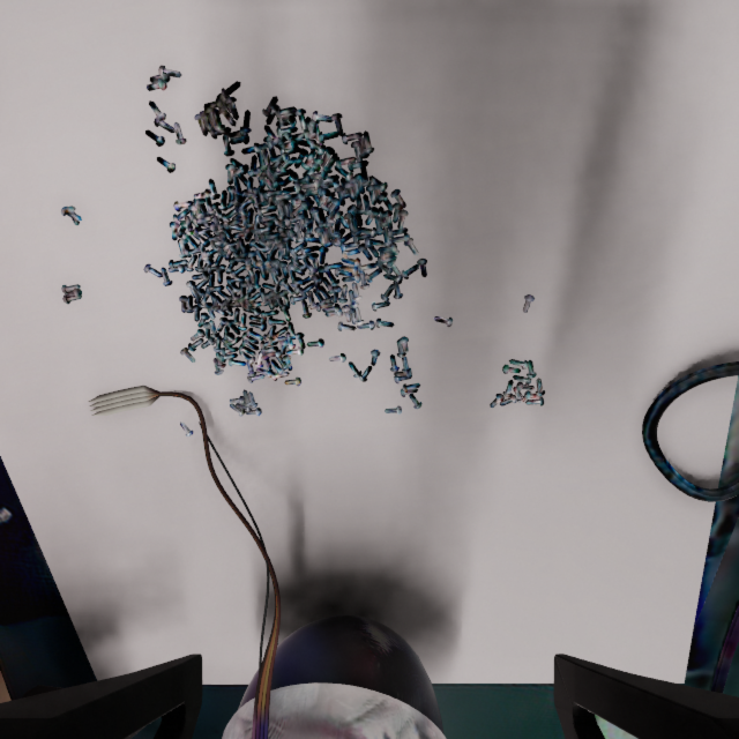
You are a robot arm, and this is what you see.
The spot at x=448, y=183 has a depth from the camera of 21.3 cm.
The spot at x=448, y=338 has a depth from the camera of 24.0 cm.
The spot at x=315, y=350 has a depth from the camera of 24.8 cm.
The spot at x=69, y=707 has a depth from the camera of 9.8 cm.
